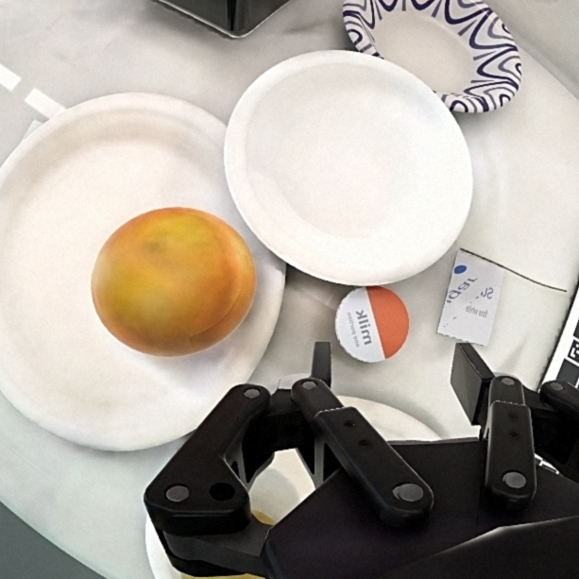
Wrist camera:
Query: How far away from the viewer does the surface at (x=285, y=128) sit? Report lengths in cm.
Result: It's 22.7 cm away.
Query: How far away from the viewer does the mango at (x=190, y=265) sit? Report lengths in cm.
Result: It's 16.8 cm away.
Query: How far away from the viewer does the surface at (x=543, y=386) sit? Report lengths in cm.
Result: It's 10.9 cm away.
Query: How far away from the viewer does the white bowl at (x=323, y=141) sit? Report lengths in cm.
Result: It's 24.2 cm away.
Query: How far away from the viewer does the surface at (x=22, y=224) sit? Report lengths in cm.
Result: It's 22.1 cm away.
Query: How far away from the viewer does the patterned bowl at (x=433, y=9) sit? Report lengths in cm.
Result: It's 25.3 cm away.
